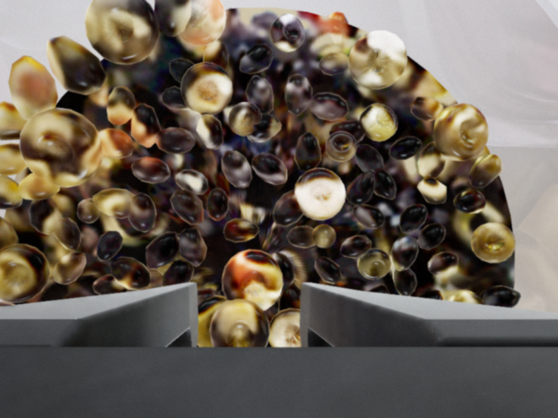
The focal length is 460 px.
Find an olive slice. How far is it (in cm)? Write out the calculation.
Location: (249, 281)
Edges: (224, 269), (282, 286)
Size in pixels = sqrt((282 - 224)^2 + (286 - 269)^2) = 60 px
Actual size ≈ 1.7 cm
Distance = focal length * actual size / size in pixels = 460 * 1.7 / 60 = 13.0 cm
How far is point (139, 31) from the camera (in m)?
0.133
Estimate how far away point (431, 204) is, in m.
0.150
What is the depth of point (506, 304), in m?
0.136
